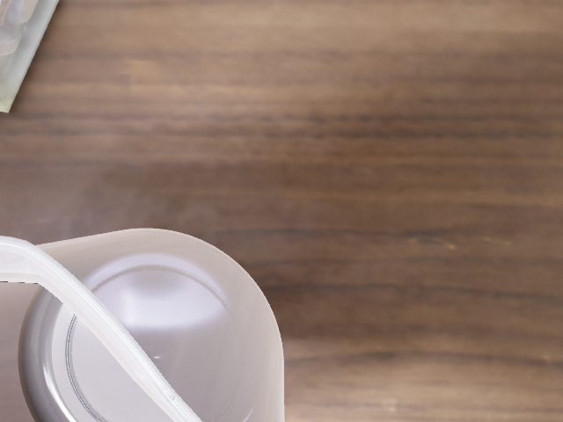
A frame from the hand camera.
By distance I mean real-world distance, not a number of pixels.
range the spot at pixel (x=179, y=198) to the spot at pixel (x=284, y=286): 4.0 centimeters
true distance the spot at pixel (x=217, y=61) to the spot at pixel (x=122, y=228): 5.5 centimeters
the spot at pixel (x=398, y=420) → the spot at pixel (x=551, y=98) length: 10.3 centimeters
